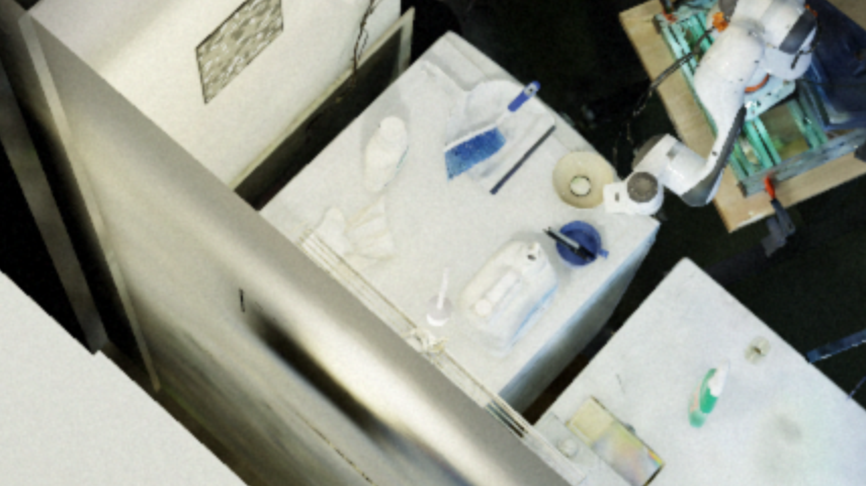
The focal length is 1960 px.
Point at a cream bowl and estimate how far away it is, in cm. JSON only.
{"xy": [589, 167], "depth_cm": 457.8}
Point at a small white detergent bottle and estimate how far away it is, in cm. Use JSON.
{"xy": [383, 165], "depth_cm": 442.2}
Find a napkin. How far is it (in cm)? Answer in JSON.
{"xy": [371, 219], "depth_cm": 450.2}
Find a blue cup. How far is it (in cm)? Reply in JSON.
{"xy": [591, 233], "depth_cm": 451.5}
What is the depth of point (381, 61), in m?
4.866
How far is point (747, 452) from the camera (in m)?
4.441
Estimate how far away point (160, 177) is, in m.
3.285
